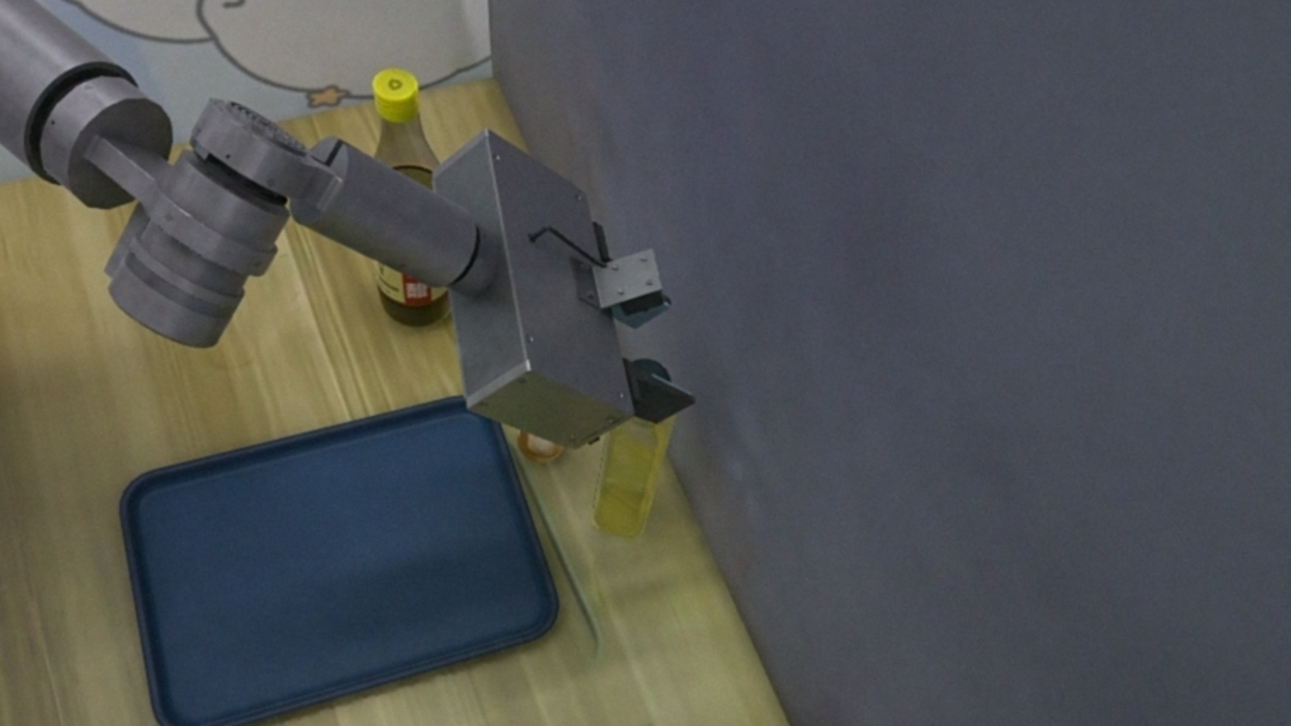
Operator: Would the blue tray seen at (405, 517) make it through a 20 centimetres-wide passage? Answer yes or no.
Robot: no
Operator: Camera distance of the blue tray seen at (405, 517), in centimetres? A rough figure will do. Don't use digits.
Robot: eighty-eight centimetres
